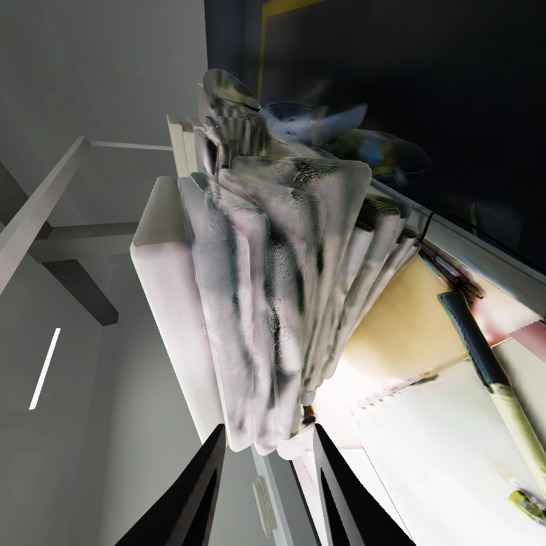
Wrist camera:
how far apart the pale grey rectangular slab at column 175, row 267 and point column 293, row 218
Somewhere around 10.3 cm.
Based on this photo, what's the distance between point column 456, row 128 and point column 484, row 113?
Around 7.2 cm, point to point.
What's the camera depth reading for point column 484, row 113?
Its depth is about 64.2 cm.
